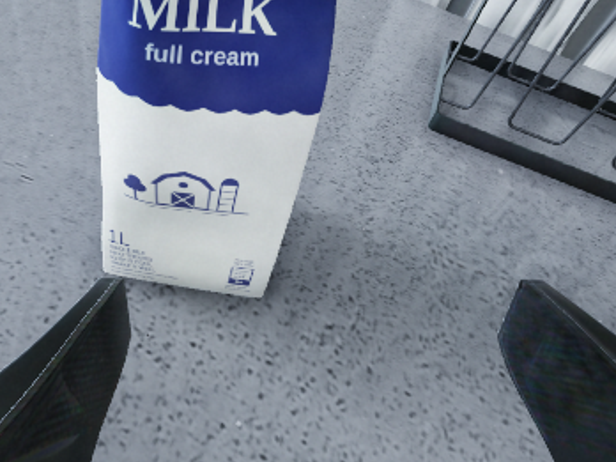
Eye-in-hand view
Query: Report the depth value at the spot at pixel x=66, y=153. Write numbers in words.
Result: two hundred forty-eight millimetres
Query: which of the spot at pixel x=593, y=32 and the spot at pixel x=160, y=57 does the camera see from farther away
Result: the spot at pixel x=593, y=32
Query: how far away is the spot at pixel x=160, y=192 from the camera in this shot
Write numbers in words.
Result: one hundred sixty millimetres
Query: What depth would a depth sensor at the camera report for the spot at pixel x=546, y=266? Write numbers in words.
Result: two hundred ninety-two millimetres
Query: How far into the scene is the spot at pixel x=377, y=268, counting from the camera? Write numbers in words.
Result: two hundred fifty-six millimetres
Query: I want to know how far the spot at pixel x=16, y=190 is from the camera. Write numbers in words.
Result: two hundred twenty-five millimetres
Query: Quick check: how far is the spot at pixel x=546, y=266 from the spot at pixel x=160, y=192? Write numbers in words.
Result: two hundred thirty-five millimetres
